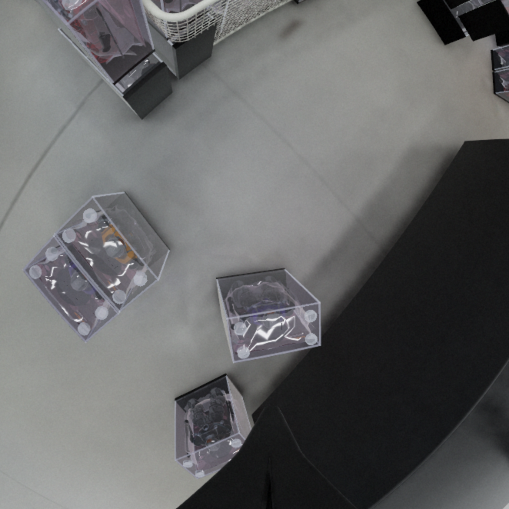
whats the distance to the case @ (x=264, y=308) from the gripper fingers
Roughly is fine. 7 in
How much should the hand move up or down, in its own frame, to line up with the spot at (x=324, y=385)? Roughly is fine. down by 5 in
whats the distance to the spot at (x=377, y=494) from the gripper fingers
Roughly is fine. 7 in
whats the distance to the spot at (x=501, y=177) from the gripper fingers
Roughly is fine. 13 in
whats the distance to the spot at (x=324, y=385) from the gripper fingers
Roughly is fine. 9 in
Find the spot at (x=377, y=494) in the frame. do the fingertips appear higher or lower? higher
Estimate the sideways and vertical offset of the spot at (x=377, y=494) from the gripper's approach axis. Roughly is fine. right by 3 in, down by 6 in
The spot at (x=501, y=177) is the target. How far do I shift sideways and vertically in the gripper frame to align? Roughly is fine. right by 10 in, up by 4 in
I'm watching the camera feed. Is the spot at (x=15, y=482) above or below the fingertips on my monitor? below
